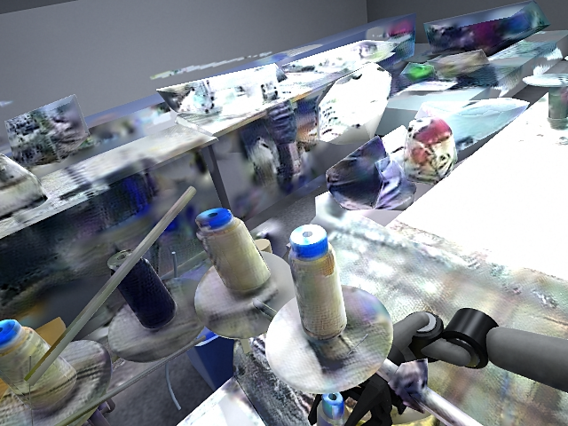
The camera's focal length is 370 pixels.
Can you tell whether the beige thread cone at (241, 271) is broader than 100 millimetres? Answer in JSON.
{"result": false}
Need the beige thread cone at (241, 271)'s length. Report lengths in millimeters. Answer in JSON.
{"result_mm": 114}
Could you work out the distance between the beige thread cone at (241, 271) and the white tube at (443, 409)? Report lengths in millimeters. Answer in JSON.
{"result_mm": 252}
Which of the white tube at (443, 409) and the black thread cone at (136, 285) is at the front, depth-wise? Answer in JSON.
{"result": "white tube"}
